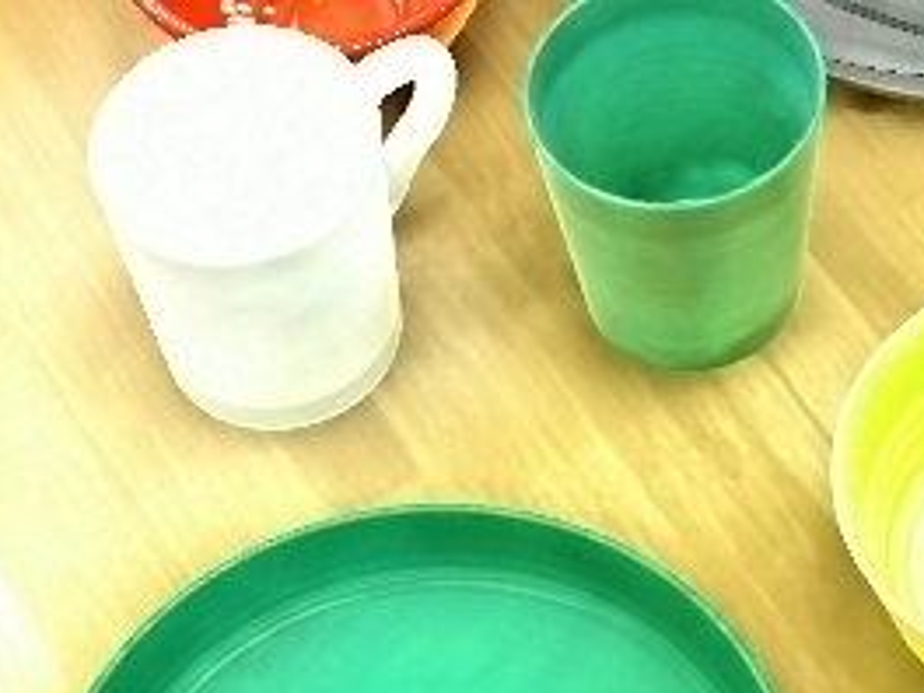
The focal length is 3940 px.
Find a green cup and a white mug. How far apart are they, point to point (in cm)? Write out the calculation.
Green cup: at (663, 110), depth ≈ 102.5 cm
White mug: at (295, 194), depth ≈ 104.0 cm
Difference in the image plane ≈ 9.9 cm
Depth difference = 104.0 − 102.5 = 1.5 cm
Straight-line distance = √(difference in the image plane² + depth difference²) = √(9.9² + 1.5²) = 10.0 cm
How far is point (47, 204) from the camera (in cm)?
107.3
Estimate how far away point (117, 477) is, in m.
1.025
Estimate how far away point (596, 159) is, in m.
1.025
